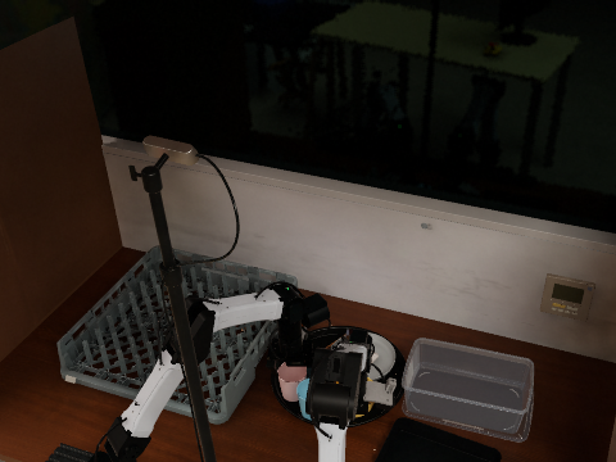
From the image, estimate how long the clear plastic bin seen at 472,377 really is. Report lengths in metres. -> around 0.32 meters
will need to grip the clear plastic bin seen at 472,377, how wide is it
Report lengths in metres. -> Probably around 0.20 meters.
